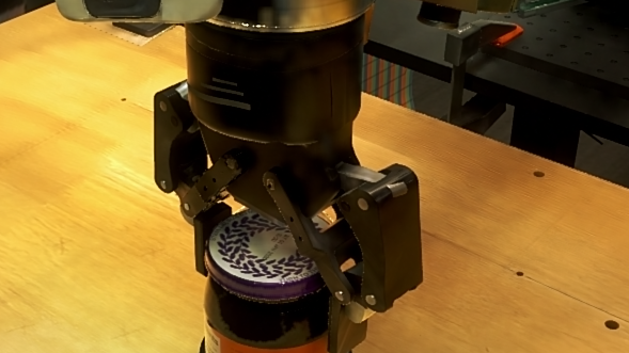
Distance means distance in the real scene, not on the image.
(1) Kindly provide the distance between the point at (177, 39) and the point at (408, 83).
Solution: 126.1 centimetres
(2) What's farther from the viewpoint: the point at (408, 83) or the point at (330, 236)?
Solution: the point at (408, 83)
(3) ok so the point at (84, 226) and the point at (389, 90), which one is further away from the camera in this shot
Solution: the point at (389, 90)
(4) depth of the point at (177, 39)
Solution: 100.5 centimetres
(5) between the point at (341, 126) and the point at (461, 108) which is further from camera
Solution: the point at (461, 108)
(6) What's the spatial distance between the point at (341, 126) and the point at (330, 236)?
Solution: 5.2 centimetres
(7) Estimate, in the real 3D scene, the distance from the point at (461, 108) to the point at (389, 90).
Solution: 116.1 centimetres
